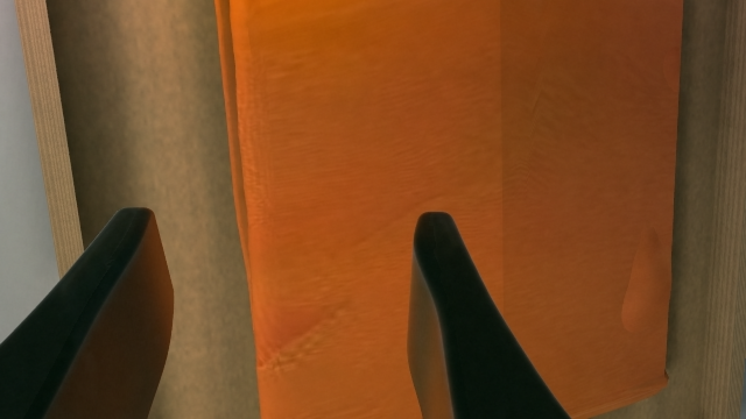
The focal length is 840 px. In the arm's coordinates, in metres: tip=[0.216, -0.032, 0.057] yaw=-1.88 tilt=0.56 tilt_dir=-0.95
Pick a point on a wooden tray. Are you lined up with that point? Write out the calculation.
Wooden tray: at (37, 63)
Spot straight below the gripper: (170, 114)
Error right in the image ≈ -0.038 m
Error up in the image ≈ 0.019 m
Image right, in the arm's axes = (cos(yaw), sin(yaw)) = (cos(-1.88), sin(-1.88)) = (-0.304, -0.953)
Image up, in the arm's axes = (-sin(yaw), cos(yaw)) = (0.953, -0.304)
Move = error right · image right + error up · image up = -0.038 · (-0.304, -0.953) + 0.019 · (0.953, -0.304) = (0.030, 0.030) m
New position = tip + move = (0.216, -0.032) + (0.030, 0.030) = (0.246, -0.002) m
Length of the move = √(0.030² + 0.030²) = 0.042 m
Lined up (within 0.02 m)? 0.042 ≥ 0.02, so no
